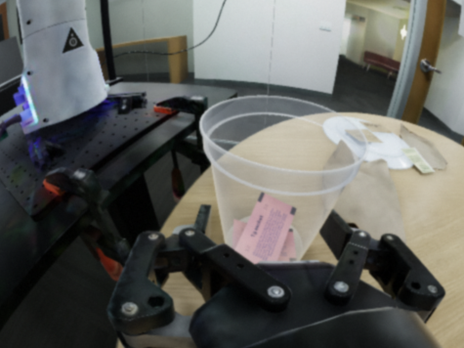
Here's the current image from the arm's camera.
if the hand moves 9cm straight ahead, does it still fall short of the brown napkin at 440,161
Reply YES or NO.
YES
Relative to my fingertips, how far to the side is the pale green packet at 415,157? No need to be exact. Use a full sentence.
Centering the tool tip on the pale green packet at 415,157 calls for a sideways translation of 29cm to the right.
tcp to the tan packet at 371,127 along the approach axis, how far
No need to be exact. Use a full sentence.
The forward distance from the fingertips along the approach axis to the tan packet at 371,127 is 22cm.
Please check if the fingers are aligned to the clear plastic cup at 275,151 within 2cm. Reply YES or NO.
NO
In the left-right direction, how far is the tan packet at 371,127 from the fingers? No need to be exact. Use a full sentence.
The side-to-side move that centers the gripper on the tan packet at 371,127 is 24cm to the right.
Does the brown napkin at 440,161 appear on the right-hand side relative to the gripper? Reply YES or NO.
YES
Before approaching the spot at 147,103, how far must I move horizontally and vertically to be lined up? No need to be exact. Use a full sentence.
To face the spot at 147,103 head-on, the hand should translate 19cm to the left and 10cm up.
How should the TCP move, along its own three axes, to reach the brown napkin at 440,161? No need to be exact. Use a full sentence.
Using the gripper's own axes, the move from the fingertips to the brown napkin at 440,161 is 38cm to the right, 2cm up and 14cm forward.
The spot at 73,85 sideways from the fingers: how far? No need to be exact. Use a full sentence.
Taken left-right from the claw, the spot at 73,85 is located 25cm to the left.
